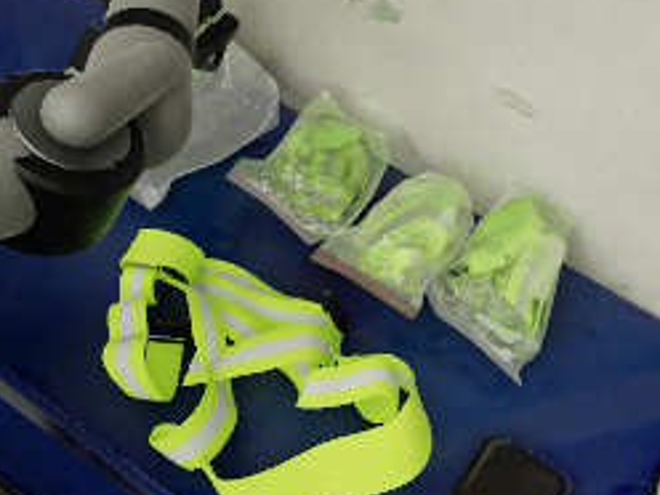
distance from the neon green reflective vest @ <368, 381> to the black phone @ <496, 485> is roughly five inches
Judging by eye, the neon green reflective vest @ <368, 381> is twenty-seven inches from the camera.
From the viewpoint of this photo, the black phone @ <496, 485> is twenty-eight inches away.
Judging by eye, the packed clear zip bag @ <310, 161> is thirty-three inches from the camera.
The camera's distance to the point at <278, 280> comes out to thirty-two inches.
